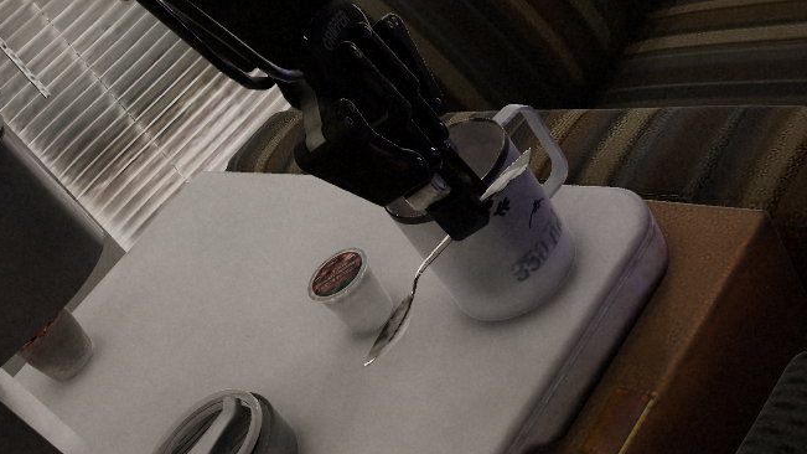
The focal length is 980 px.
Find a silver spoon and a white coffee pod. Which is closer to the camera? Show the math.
Silver spoon: at (401, 325), depth ≈ 50.1 cm
White coffee pod: at (342, 271), depth ≈ 68.4 cm
Compare the depths: 50.1 < 68.4
Closer: silver spoon
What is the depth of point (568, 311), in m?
0.593
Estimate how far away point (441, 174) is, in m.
0.447
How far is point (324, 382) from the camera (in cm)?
68.3
